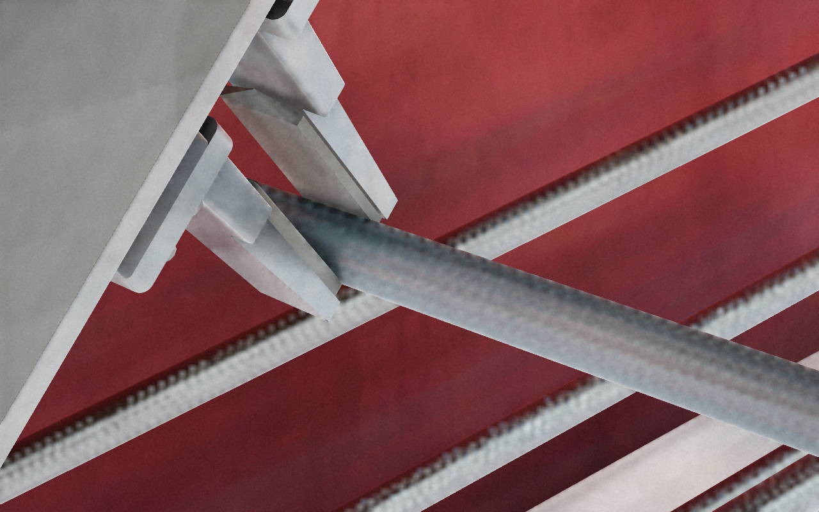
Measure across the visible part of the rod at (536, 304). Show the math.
True span ≈ 1.2 cm
Edges: (520, 348), (546, 278)
Span in the image = √((546 − 520)² + (348 − 278)²) = 75 px
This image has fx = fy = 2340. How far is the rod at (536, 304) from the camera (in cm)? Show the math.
Distance = focal length × true span / span in the image = 2340 × 1.2 / 75 = 37.4 cm
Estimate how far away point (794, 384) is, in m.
0.352
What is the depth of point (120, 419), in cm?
59.1
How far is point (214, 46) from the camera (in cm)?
32.4
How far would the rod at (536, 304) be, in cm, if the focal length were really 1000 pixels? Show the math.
Distance = focal length × true span / span in the image = 1000 × 1.2 / 75 = 16.0 cm
